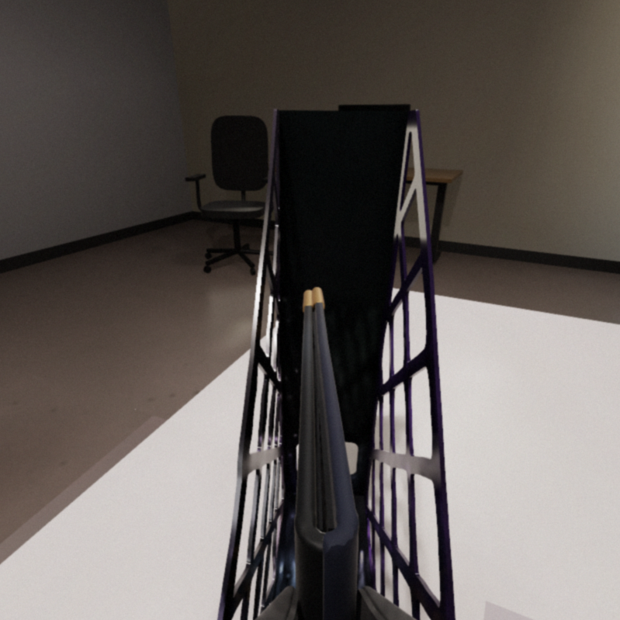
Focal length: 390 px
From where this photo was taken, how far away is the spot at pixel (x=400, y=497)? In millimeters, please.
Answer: 343 millimeters.
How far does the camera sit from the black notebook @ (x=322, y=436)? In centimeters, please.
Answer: 9.6 centimeters.
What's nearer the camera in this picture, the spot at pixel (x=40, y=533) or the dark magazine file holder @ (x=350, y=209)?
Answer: The dark magazine file holder @ (x=350, y=209).
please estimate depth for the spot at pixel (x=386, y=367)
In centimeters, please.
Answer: 53.3 centimeters.
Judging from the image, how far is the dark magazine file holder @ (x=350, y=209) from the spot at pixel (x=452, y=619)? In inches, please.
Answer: 7.8 inches.
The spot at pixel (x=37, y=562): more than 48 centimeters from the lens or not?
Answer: No.
